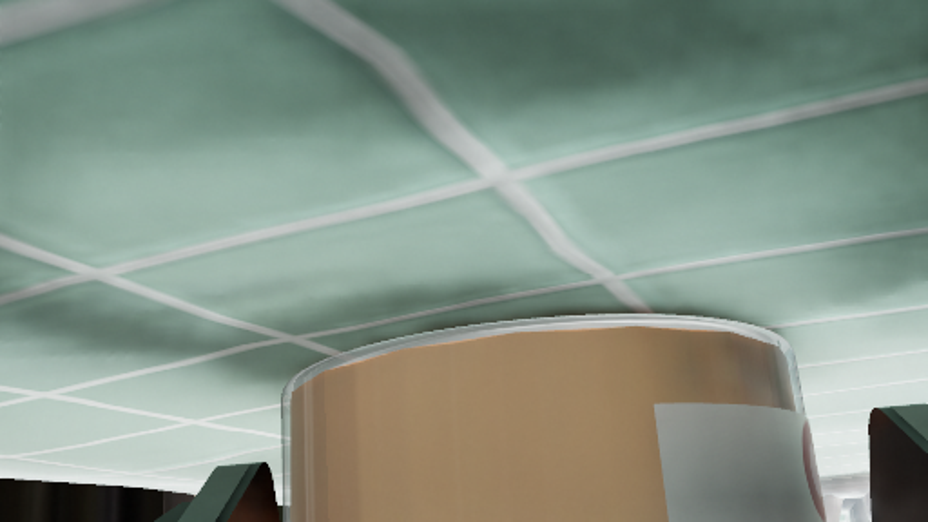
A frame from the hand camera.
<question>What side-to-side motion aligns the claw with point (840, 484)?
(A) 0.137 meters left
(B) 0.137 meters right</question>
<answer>B</answer>
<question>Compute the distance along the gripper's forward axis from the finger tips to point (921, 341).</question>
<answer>0.023 meters</answer>
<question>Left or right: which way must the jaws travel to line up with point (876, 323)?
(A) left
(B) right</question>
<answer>B</answer>
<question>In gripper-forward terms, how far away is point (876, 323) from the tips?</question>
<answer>0.008 meters</answer>
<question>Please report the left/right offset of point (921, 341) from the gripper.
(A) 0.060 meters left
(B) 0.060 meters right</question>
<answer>B</answer>
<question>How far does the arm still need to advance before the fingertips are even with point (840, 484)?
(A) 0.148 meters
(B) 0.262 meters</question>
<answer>B</answer>
